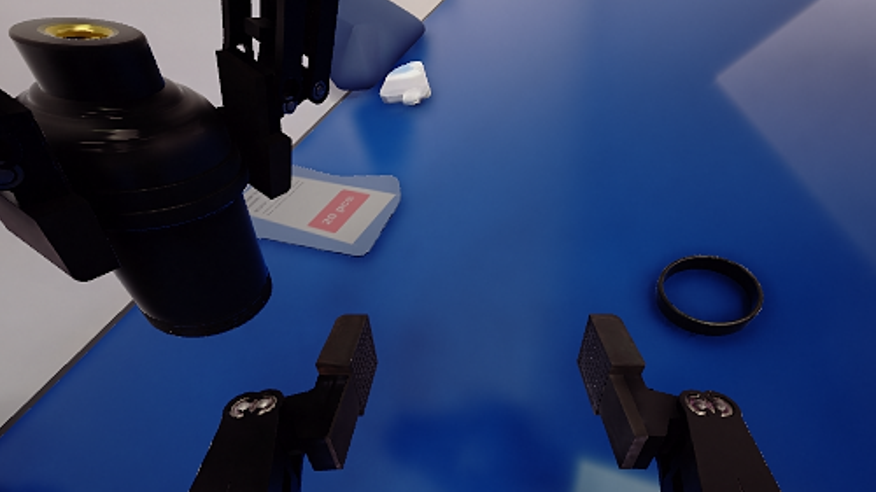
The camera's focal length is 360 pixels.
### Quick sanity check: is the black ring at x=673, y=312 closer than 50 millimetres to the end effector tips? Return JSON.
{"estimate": false}

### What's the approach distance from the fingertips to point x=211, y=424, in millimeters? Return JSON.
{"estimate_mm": 44}

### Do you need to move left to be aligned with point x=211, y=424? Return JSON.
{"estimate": true}

